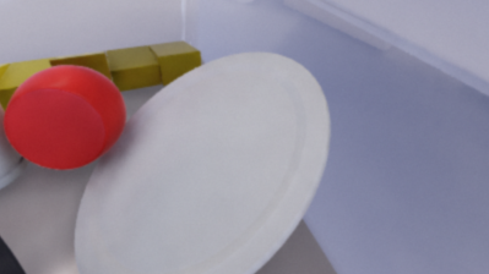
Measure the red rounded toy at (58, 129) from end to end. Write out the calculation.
Physical span ≈ 4.7 cm
Endpoints: (41, 166), (89, 68)
Span in pixels = √((89 − 41)² + (166 − 68)²) = 109 px
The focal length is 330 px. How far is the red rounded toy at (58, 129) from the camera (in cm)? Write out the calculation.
Distance = focal length × physical span ÷ span in pixels = 330 × 4.7 ÷ 109 = 14.2 cm
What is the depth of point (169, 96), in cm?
16.6
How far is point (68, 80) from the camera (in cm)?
13.9
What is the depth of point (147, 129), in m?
0.157
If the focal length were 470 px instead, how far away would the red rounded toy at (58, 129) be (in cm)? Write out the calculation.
Distance = focal length × physical span ÷ span in pixels = 470 × 4.7 ÷ 109 = 20.3 cm
